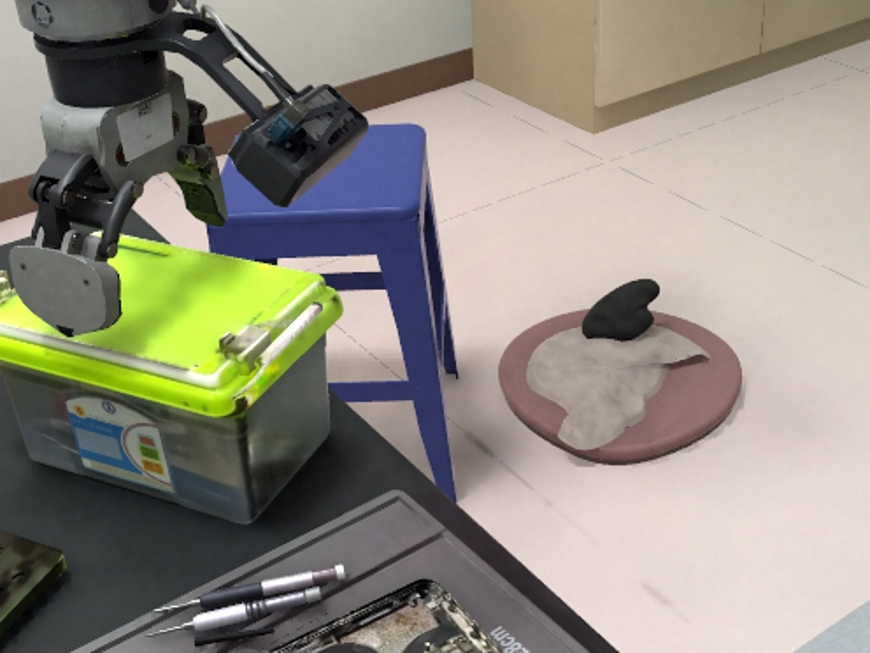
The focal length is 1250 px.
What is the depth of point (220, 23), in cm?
57.7
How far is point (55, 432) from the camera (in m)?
0.711
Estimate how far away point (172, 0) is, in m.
0.603
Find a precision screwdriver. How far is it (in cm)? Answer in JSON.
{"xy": [207, 618], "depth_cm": 60.6}
